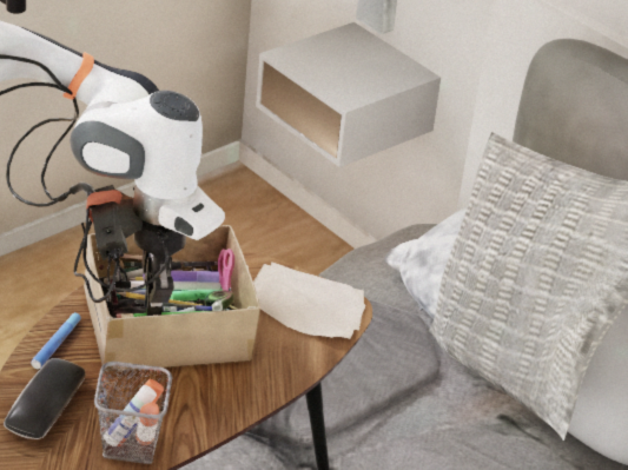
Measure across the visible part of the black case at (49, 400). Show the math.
Real size ≈ 6.3 cm
Endpoints: (27, 386), (63, 410)
Size in the image = √((63 − 27)² + (410 − 386)²) = 43 px
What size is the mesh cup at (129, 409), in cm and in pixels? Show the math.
Real size ≈ 13.6 cm
Endpoints: (123, 460), (136, 364)
Size in the image = √((136 − 123)² + (460 − 364)²) = 97 px
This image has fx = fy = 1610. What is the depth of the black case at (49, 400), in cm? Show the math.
Distance = focal length × real size ÷ size in the image = 1610 × 6.3 ÷ 43 = 235.9 cm
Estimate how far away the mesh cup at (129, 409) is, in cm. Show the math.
Distance = focal length × real size ÷ size in the image = 1610 × 13.6 ÷ 97 = 225.7 cm
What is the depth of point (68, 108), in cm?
401.3
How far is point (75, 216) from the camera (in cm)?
420.5
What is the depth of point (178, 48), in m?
4.163
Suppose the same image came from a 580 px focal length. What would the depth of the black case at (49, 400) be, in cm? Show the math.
Distance = focal length × real size ÷ size in the image = 580 × 6.3 ÷ 43 = 85.0 cm
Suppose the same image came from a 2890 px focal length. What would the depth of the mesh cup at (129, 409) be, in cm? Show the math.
Distance = focal length × real size ÷ size in the image = 2890 × 13.6 ÷ 97 = 405.2 cm
